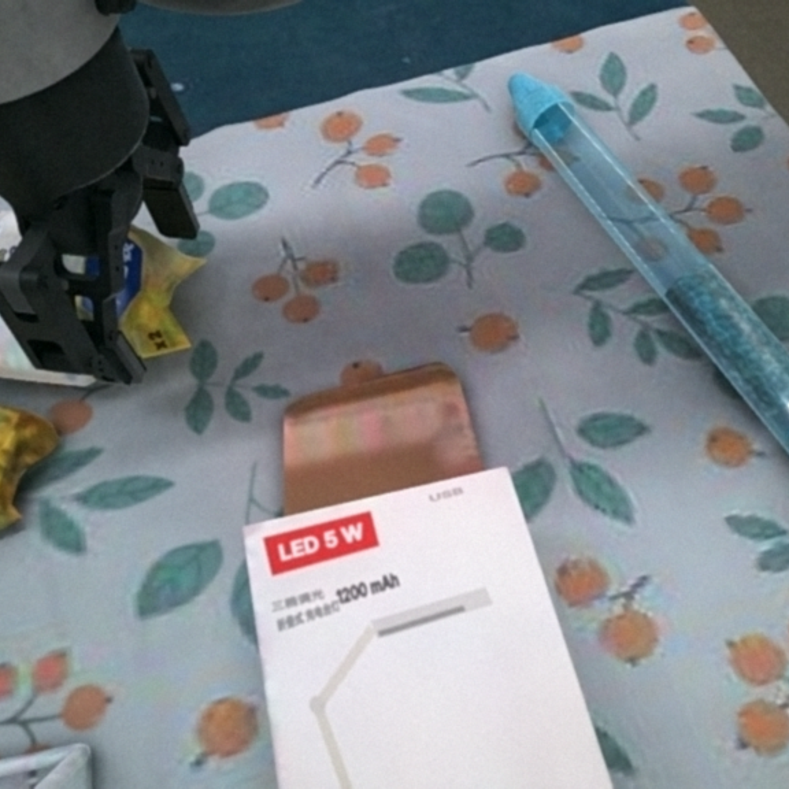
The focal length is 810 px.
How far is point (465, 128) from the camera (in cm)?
51.1
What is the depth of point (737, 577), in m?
0.358
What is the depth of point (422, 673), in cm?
26.9
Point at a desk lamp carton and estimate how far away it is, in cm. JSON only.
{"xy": [415, 662], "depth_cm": 27.1}
